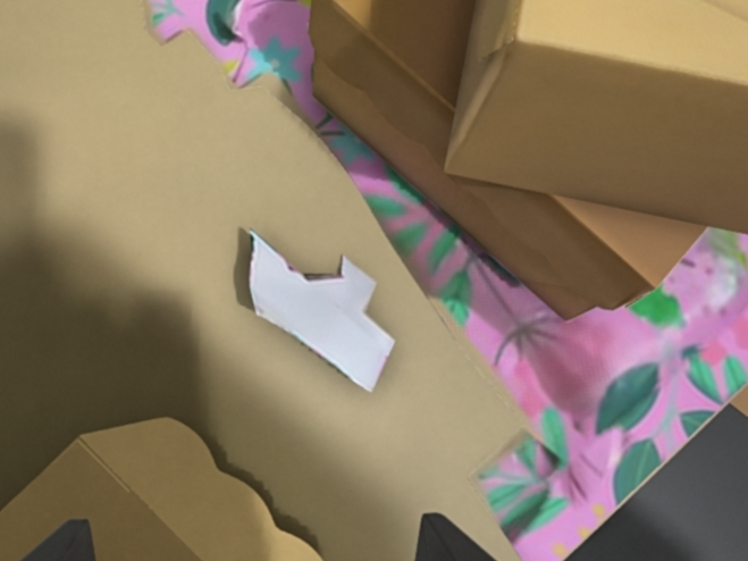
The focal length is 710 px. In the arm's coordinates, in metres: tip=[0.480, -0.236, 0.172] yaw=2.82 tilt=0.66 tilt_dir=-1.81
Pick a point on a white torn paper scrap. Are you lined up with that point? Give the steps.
White torn paper scrap: pixel (299, 309)
Where the gripper would land, going straight down: (286, 491)
Gap right in the picture ≈ 0.005 m
Gap up in the picture ≈ 0.068 m
Picture right, in the arm's axes = (cos(yaw), sin(yaw)) = (cos(2.82), sin(2.82)) = (-0.949, 0.316)
Picture up, in the arm's axes = (-sin(yaw), cos(yaw)) = (-0.316, -0.949)
Move = gap right × picture right + gap up × picture up = 0.005 × (-0.949, 0.316) + 0.068 × (-0.316, -0.949) = (-0.026, -0.063) m
New position = tip + move = (0.480, -0.236) + (-0.026, -0.063) = (0.454, -0.299) m
Distance to move = √((-0.026)² + (-0.063)²) = 0.068 m
Lined up (within 0.02 m)? 0.068 ≥ 0.02, so no
